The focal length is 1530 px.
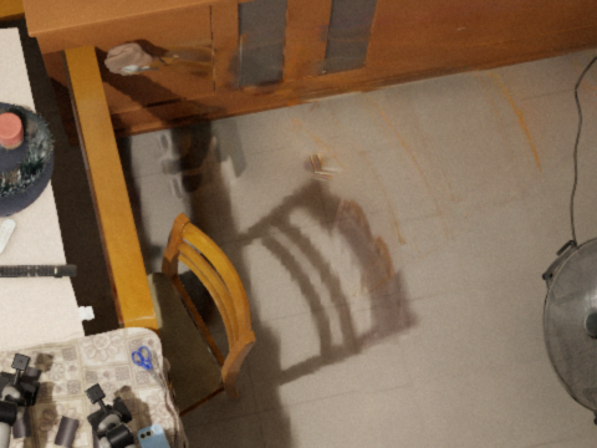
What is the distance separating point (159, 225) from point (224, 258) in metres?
0.962

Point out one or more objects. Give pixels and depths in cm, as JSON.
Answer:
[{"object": "chair", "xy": [187, 371], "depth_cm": 464.1}, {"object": "cream table runner", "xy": [36, 320], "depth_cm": 434.9}, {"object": "blue handled scissors", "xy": [147, 365], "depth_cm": 429.3}, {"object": "black remote control", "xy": [23, 273], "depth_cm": 437.3}]

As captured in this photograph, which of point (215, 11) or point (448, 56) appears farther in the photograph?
point (448, 56)

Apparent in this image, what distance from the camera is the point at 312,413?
16.557 feet

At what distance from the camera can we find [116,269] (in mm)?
4404

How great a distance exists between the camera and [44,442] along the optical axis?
4.239 metres

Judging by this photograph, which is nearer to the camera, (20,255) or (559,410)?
(20,255)

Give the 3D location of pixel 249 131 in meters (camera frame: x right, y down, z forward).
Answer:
(-0.172, -0.324, 5.335)

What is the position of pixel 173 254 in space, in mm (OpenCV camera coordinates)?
(-370, 90, 4516)

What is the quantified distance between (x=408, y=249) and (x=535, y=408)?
0.682 metres

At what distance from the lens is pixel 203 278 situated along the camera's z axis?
4514 millimetres

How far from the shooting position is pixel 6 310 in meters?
4.354

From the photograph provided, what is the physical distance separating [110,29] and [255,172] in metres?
0.948

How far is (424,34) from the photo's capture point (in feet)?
16.605

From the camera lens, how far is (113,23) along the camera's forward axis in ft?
14.768

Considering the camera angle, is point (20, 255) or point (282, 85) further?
point (282, 85)

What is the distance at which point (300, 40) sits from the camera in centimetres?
489.1

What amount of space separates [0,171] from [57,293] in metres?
0.410
